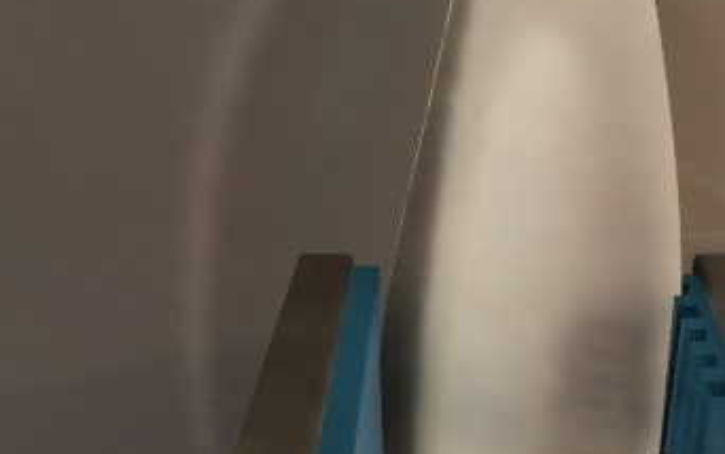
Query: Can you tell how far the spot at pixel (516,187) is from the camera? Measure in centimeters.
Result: I'd estimate 9.3 centimeters.
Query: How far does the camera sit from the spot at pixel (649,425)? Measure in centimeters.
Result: Looks like 10.3 centimeters.
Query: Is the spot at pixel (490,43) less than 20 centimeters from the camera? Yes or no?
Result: yes
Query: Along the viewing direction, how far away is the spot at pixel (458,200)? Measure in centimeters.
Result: The spot at pixel (458,200) sits about 9.4 centimeters away.
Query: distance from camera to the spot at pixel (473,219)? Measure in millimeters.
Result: The depth is 94 millimeters.
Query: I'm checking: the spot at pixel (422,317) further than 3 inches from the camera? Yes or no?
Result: yes
